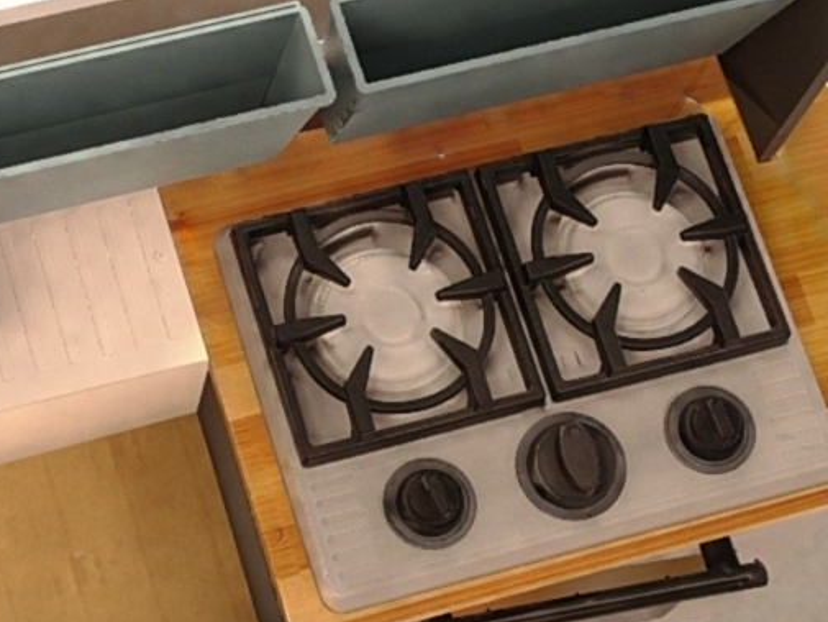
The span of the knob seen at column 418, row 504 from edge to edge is 4 centimeters.
